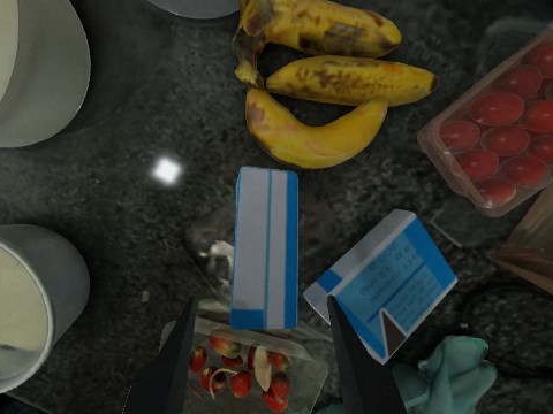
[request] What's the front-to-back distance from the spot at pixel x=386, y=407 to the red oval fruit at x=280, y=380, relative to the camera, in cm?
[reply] 16.8
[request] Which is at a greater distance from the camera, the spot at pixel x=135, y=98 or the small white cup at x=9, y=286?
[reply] spot at pixel x=135, y=98
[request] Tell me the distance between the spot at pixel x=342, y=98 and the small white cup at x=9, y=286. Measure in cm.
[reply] 28.7
